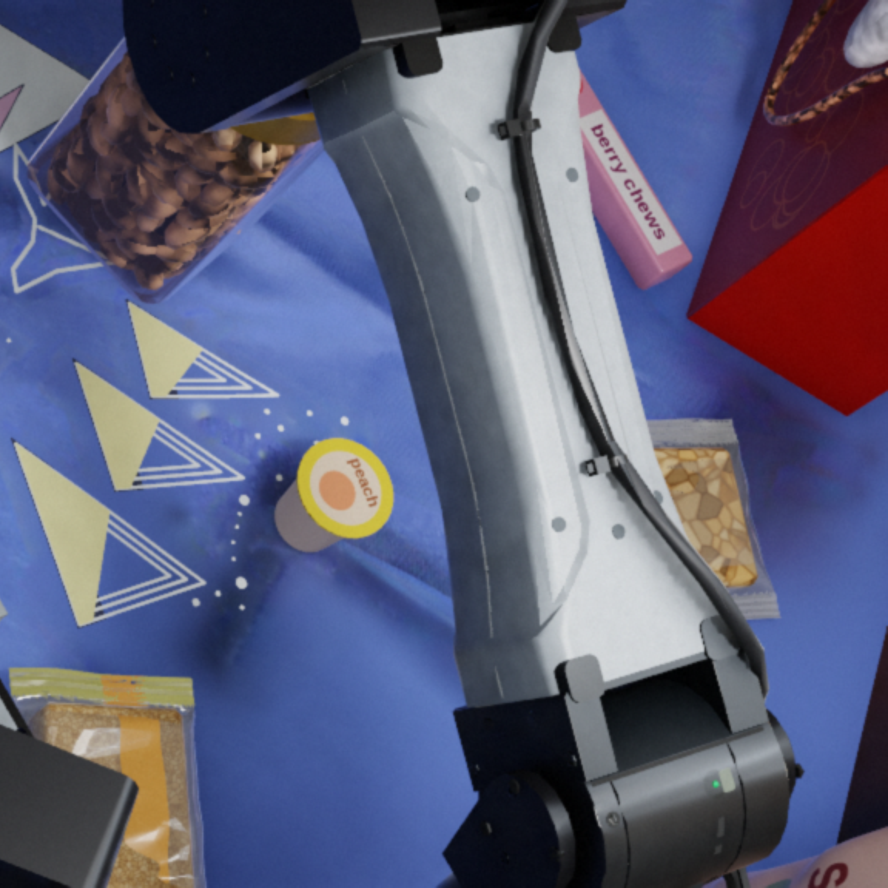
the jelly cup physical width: 1.8 inches.
